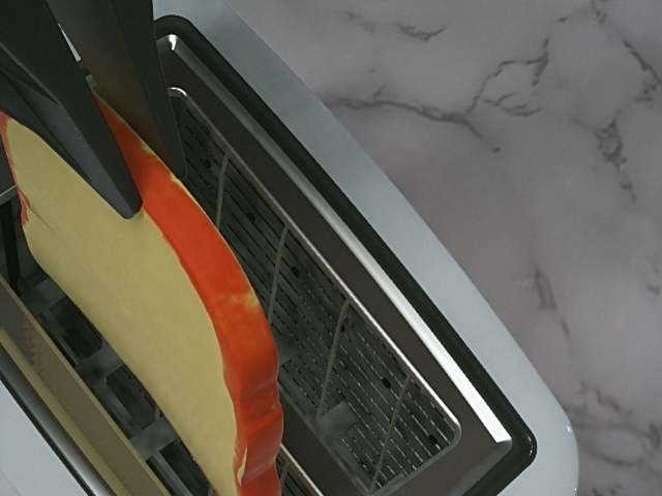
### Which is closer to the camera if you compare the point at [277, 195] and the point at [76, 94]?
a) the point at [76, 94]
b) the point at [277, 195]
a

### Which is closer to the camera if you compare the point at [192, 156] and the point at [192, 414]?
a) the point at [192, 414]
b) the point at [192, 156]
a

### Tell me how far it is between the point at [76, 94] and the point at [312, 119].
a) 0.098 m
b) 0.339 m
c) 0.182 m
c

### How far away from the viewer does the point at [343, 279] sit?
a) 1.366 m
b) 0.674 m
b

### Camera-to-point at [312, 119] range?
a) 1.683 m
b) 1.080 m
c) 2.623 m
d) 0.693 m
d

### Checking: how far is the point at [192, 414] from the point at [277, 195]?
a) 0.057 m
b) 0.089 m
b

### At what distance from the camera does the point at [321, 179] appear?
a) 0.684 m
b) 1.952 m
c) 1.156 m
a

